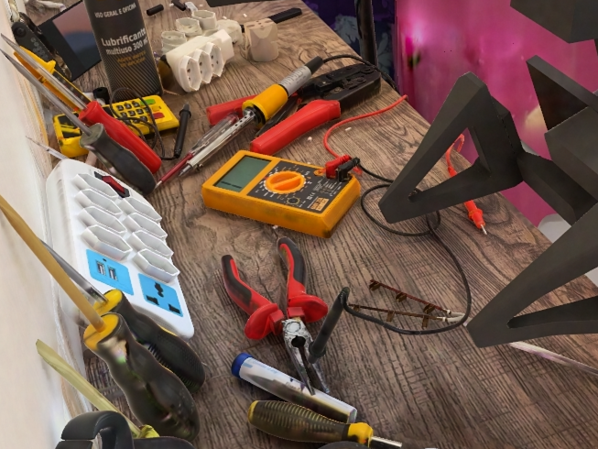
- Quick one: depth of the white tube located at 273,386? (Unit: millimetres) Digits only.
= 497
- Quick one: depth of the white plug adapter located at 187,64? (Unit: millimetres) Digits only.
= 861
- Quick one: depth of the grey screwdriver located at 110,152? (Unit: millimetres) Digits only.
= 676
- Quick one: depth of the spot at 335,244? (Unit: millimetres) Digits only.
= 631
- Quick one: depth of the spot at 82,344? (Unit: millimetres) Digits only.
= 555
- Quick one: depth of the black yellow screwdriver located at 179,415? (Unit: millimetres) Digits only.
= 456
- distance from camera to the spot at 148,29? (Unit: millimetres) Digits only.
= 1057
